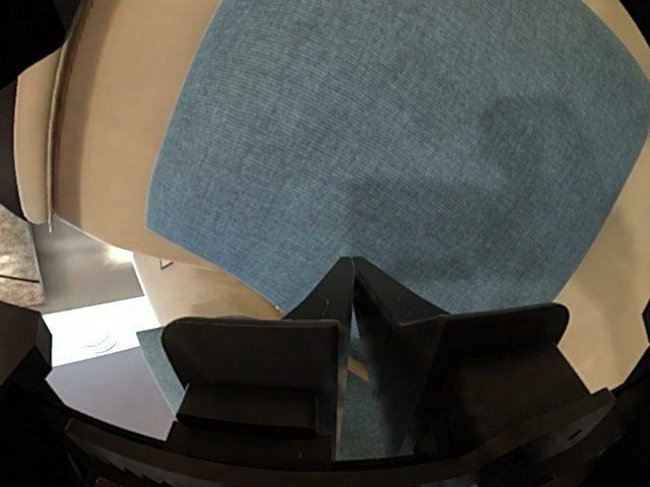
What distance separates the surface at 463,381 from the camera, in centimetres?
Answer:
Its depth is about 3.7 centimetres.
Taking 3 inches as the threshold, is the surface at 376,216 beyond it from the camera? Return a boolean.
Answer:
true
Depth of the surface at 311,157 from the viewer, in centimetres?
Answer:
Estimated at 14.6 centimetres.
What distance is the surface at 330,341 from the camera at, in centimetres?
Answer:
It's roughly 3.8 centimetres from the lens.
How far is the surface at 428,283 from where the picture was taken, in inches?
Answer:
That's 6.9 inches.
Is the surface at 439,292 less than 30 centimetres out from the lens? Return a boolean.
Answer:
true
